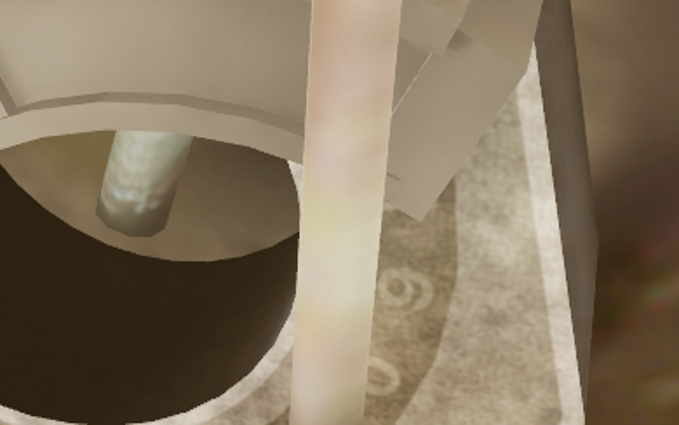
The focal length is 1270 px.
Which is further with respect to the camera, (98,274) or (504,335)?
(98,274)

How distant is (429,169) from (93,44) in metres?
0.035

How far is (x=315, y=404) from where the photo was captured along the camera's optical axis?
6.5 cm

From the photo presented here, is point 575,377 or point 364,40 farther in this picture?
point 575,377

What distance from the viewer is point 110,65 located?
0.125m

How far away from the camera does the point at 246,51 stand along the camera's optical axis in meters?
0.121

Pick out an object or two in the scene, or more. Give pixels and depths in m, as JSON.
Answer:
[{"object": "green handled screwdriver", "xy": [338, 180], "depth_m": 0.058}, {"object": "pale cylinder", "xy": [134, 209], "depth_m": 0.199}]

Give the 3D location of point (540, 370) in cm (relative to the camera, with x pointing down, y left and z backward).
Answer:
(1.9, -2.5, -15.6)

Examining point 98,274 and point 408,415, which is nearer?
point 408,415

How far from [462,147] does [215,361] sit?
0.246 feet

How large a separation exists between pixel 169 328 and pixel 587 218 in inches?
2.60

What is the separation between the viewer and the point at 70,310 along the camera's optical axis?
200mm

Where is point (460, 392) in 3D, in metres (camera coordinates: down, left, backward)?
(0.023, -0.015, -0.160)

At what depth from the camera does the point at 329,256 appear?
0.061 metres

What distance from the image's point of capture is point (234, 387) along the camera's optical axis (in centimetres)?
16.8

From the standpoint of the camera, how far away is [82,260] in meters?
0.211

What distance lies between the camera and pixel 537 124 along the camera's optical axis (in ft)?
0.459
